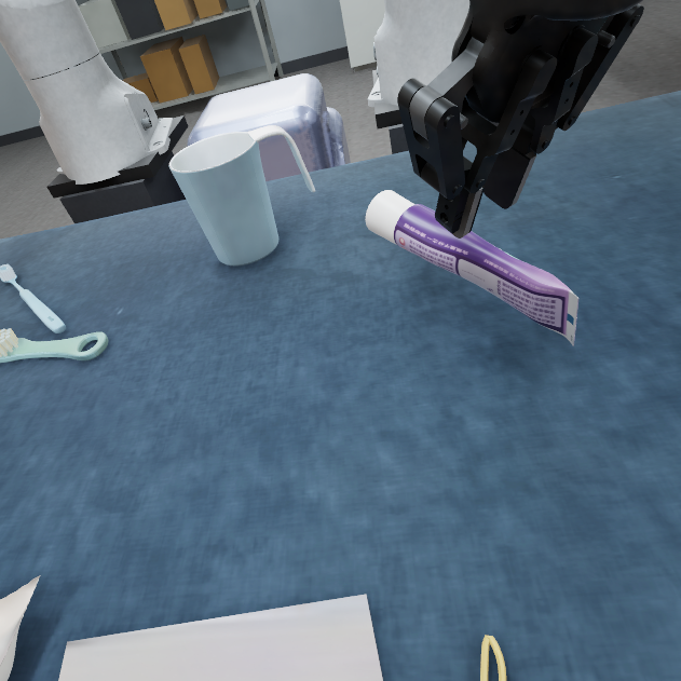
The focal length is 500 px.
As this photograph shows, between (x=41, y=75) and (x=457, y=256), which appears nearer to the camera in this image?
(x=457, y=256)

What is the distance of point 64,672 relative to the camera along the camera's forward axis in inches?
9.30

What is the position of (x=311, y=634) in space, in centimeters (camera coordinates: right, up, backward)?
(-1.4, -13.6, -22.9)

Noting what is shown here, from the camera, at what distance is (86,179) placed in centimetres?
73.5

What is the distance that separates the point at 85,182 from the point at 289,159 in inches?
11.95

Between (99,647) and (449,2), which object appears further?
(449,2)

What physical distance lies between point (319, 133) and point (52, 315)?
1.526 feet

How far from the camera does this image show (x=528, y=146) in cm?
28.1

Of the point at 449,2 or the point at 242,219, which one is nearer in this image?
the point at 242,219

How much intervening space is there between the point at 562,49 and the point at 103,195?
2.292 ft

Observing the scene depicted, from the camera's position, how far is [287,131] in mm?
738

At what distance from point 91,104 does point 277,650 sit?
72.9cm

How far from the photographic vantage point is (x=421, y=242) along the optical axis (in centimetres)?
34.8

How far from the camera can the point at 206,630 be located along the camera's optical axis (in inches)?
9.39

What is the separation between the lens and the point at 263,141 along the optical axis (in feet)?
2.451

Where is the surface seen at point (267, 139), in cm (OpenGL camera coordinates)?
(-10.9, 29.4, -74.5)

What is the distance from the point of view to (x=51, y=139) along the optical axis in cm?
73.5

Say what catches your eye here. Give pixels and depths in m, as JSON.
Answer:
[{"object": "light blue cup", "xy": [242, 200], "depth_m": 0.446}, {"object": "purple toothpaste tube", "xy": [487, 269], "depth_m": 0.316}, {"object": "toothbrush", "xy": [33, 301], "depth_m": 0.511}]
